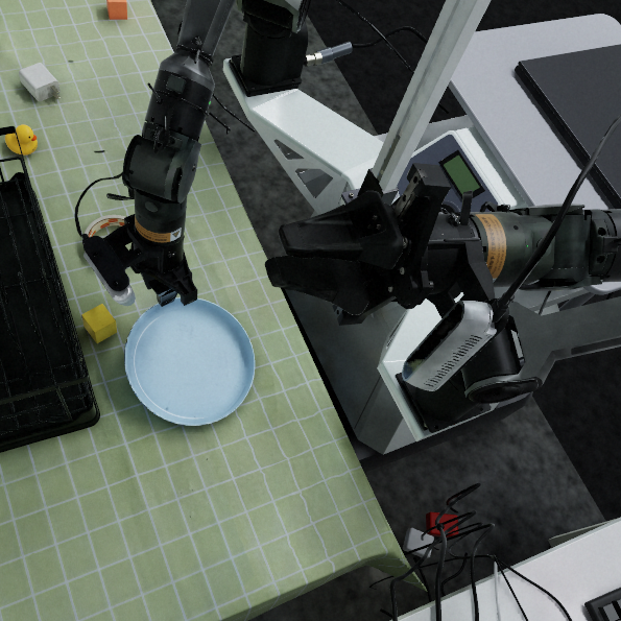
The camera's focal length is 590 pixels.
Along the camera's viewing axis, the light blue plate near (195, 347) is 830 mm out.
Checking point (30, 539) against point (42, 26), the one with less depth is point (30, 539).
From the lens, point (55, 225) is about 900 mm away.
